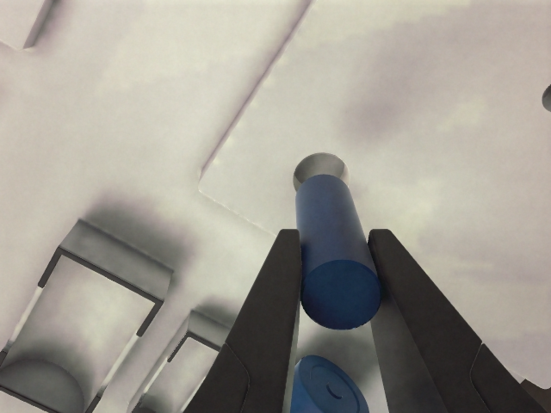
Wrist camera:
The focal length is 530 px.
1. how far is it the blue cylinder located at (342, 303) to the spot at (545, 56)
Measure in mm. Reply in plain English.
Roughly 101 mm.
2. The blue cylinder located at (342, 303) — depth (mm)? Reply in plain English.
101 mm or so.
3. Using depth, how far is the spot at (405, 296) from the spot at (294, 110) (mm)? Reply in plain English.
I get 79 mm.
